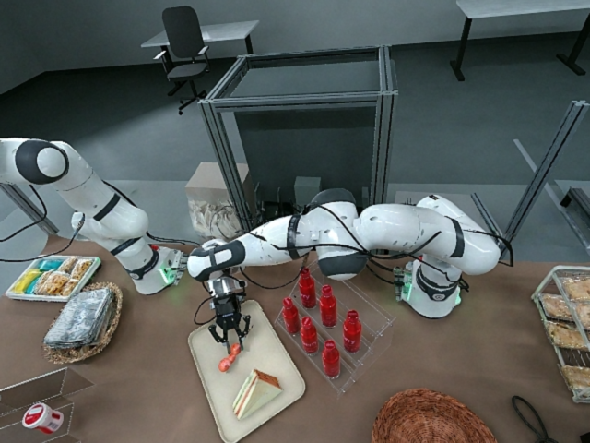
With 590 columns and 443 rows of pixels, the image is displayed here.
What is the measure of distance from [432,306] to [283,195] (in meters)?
1.01

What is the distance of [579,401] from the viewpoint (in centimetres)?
80.8

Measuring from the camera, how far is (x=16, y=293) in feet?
4.24

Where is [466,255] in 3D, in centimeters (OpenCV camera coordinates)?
(40.2, 7.9, 72.6)

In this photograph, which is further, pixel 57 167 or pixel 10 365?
pixel 10 365

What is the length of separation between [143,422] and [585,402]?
122.0 centimetres

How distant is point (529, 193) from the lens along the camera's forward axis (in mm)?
1500

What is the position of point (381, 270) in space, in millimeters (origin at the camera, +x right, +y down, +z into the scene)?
(329, 188, 1183)

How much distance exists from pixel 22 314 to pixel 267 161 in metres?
1.22

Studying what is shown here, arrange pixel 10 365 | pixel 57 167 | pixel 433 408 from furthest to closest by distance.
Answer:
pixel 10 365 > pixel 433 408 > pixel 57 167

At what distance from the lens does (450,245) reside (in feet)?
2.38

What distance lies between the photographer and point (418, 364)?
934 millimetres

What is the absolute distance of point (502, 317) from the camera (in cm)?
100.4

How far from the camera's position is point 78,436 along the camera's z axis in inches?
35.64

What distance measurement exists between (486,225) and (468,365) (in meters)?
1.44

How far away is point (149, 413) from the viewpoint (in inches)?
36.47

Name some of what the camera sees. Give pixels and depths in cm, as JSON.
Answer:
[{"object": "red bottle", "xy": [354, 347], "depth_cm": 86.7}, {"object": "silver package", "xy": [77, 323], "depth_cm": 109.9}, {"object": "meat skewer", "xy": [224, 365], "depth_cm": 95.4}, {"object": "red white container", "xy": [38, 416], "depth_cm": 79.0}, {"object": "white rectangular tray", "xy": [81, 285], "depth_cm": 125.7}]

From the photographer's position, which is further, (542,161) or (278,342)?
(542,161)
